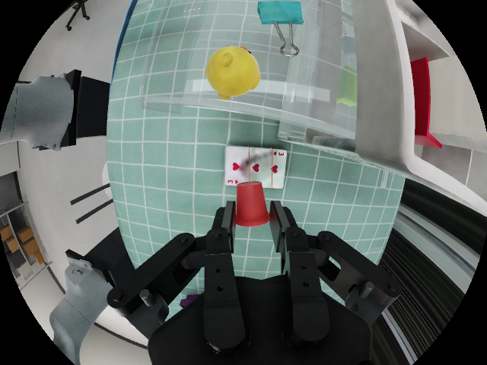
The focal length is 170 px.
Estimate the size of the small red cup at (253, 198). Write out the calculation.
Actual span ≈ 3.8 cm
Endpoints: (253, 180), (253, 226)
Apparent span = 226 - 180 = 46 px
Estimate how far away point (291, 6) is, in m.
0.074
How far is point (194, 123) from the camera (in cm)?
23.1
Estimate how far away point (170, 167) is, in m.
0.249
